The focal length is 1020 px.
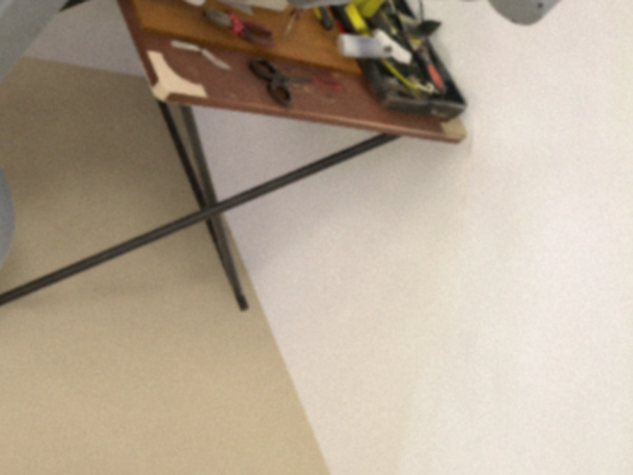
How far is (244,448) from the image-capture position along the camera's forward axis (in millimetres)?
2215

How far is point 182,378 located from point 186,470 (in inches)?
8.65

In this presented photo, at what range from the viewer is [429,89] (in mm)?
2010

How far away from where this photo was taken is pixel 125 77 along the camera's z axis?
2710 millimetres

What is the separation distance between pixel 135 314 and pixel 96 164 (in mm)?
418

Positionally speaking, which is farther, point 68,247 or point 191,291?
point 191,291

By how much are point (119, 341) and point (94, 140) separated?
0.570 m

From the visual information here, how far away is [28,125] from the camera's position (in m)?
2.384

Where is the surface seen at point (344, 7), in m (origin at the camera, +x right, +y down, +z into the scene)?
(0.056, -0.455, 2.030)

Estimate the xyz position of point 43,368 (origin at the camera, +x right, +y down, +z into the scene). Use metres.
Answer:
(-0.539, 0.259, 2.015)

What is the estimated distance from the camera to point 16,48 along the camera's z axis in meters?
1.540

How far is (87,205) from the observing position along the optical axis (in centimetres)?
235.1

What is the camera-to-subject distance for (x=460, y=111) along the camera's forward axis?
205.0 cm

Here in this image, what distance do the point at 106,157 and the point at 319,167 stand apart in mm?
692

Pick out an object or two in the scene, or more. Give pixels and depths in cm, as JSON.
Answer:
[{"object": "black scissors", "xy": [274, 79], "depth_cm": 172.9}, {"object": "white bottle", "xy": [368, 48], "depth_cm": 190.6}, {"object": "red pliers", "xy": [225, 21], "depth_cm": 170.7}]

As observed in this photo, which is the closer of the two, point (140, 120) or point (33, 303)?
point (33, 303)

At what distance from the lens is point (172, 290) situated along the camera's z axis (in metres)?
2.361

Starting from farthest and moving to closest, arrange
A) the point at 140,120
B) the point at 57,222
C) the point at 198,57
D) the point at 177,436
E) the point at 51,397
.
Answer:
the point at 140,120, the point at 57,222, the point at 177,436, the point at 51,397, the point at 198,57
